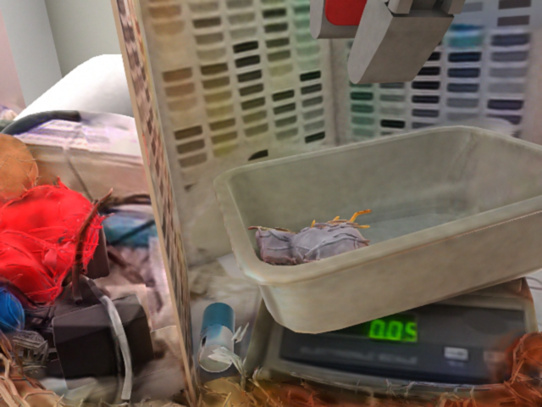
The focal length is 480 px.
depth of point (x=226, y=239)	22 inches.
point (x=441, y=11)/point (x=196, y=308) closer to camera	Point (x=441, y=11).
camera proximity point (x=471, y=210) vs point (x=30, y=392)	Point (x=30, y=392).
